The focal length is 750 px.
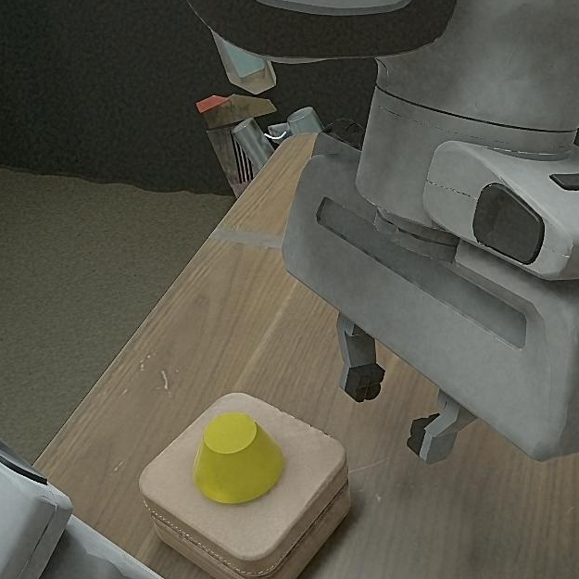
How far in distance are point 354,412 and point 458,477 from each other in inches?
3.47

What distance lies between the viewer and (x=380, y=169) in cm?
31.3

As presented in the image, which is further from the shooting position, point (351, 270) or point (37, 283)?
point (37, 283)

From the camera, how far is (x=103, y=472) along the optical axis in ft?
1.701

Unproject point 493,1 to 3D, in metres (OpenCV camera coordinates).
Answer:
(0.073, -0.103, 0.268)

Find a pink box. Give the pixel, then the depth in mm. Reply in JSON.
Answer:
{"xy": [251, 565], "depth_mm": 401}

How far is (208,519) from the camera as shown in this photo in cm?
41.9

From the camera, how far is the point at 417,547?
1.463 ft

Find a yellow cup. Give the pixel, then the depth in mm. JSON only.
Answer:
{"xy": [244, 447], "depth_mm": 415}

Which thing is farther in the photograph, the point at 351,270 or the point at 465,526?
the point at 465,526

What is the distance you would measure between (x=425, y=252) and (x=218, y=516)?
198mm

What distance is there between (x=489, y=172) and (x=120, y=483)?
34.5cm

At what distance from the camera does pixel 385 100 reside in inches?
12.09

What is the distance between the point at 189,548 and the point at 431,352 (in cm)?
20.4

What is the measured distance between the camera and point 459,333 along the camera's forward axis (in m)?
0.321

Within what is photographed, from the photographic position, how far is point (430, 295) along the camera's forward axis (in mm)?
334

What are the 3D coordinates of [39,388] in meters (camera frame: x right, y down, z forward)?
(-0.615, 0.244, 1.862)

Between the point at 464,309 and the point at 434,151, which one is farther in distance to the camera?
the point at 464,309

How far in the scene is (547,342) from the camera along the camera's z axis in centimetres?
27.7
